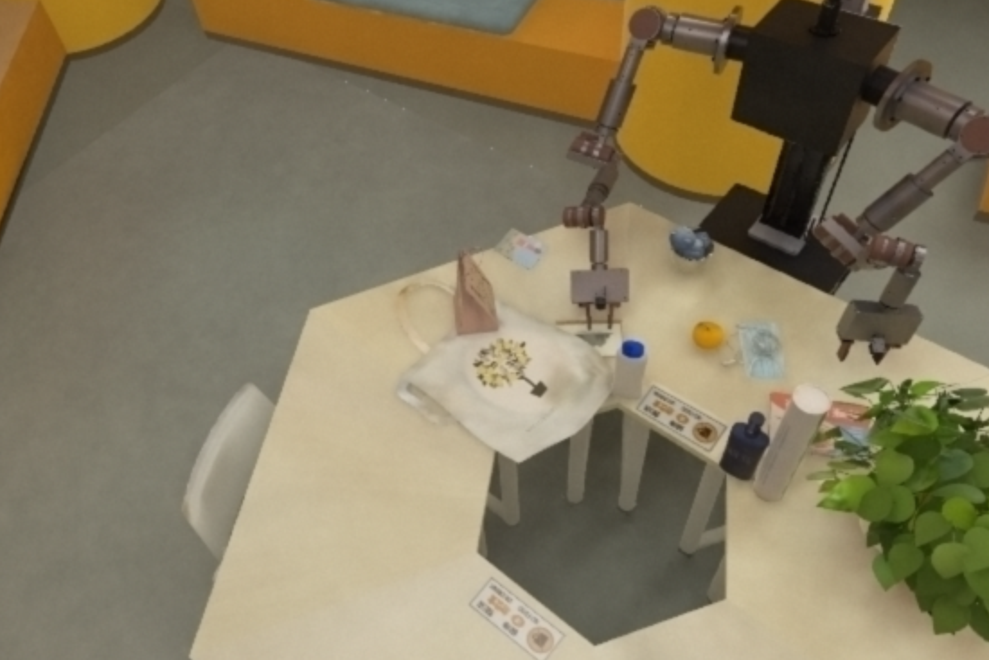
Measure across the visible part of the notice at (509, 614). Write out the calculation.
True span ≈ 20.3 cm
Opposite edges: (478, 589), (555, 650)
Apparent span = sqrt((555 - 478)^2 + (650 - 589)^2) = 98 px
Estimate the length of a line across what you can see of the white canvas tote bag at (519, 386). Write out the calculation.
True span ≈ 55.0 cm
Opposite edges: (406, 333), (589, 419)
Apparent span = sqrt((589 - 406)^2 + (419 - 333)^2) = 202 px
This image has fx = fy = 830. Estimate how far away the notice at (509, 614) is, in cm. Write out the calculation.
Distance from the camera = focal length * true span / apparent span = 830 * 20.3 / 98 = 171.9 cm
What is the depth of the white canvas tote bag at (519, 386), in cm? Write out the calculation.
Distance from the camera = focal length * true span / apparent span = 830 * 55.0 / 202 = 226.0 cm
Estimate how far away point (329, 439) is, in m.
2.151
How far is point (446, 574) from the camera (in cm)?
189.0
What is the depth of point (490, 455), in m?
2.052
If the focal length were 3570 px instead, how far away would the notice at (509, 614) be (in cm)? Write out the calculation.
Distance from the camera = focal length * true span / apparent span = 3570 * 20.3 / 98 = 739.5 cm
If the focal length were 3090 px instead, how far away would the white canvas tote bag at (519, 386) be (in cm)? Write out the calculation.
Distance from the camera = focal length * true span / apparent span = 3090 * 55.0 / 202 = 841.3 cm
